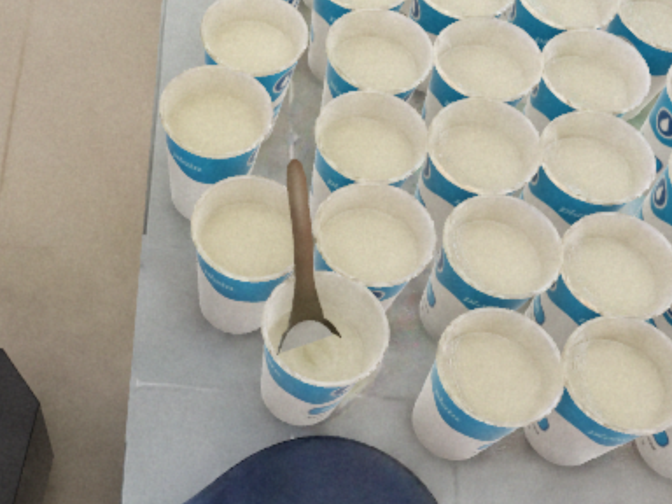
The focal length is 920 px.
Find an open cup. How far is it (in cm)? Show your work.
Location: (238, 20)
Opposite edges: (203, 42), (290, 78)
Span in the image = √((290 - 203)² + (78 - 42)²) = 94 px
Actual span ≈ 6.3 cm
Depth = focal length × actual span / span in the image = 920 × 6.3 / 94 = 61.7 cm
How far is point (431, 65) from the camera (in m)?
0.591
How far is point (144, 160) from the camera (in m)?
1.590
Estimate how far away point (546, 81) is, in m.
0.594
